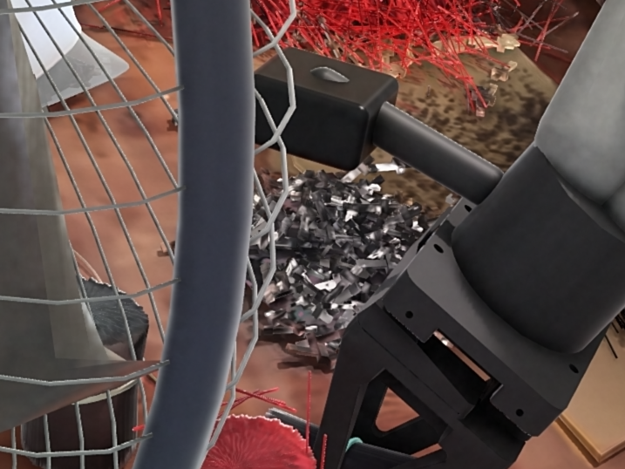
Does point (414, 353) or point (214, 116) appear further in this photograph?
point (414, 353)

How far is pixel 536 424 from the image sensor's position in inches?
27.73

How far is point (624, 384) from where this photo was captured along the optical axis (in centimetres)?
87.8

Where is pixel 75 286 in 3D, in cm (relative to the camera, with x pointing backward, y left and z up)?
(-36.2, 3.7, -0.8)

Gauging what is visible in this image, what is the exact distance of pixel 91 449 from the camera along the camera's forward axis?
789 millimetres

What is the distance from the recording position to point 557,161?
71.0cm

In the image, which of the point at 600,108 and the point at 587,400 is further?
the point at 587,400

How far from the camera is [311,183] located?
94.8cm

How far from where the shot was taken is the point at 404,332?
0.72 meters

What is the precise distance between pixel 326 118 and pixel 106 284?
115 mm

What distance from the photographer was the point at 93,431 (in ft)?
2.58

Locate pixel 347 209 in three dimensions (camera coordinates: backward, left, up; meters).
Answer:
(-0.932, -0.014, 0.010)

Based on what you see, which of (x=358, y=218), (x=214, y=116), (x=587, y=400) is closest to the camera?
(x=214, y=116)

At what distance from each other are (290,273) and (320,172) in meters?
0.07

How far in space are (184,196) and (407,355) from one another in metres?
0.40

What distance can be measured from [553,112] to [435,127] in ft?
0.95

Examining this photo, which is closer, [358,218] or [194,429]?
[194,429]

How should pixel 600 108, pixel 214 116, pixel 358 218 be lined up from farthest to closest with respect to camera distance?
pixel 358 218
pixel 600 108
pixel 214 116

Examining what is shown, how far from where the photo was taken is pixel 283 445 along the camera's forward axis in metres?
0.69

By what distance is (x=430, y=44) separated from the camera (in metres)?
1.03

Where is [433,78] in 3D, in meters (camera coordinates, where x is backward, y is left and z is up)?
(-1.036, -0.054, 0.070)

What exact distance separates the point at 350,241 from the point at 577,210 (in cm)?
21.0

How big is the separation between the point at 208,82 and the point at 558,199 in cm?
40.4
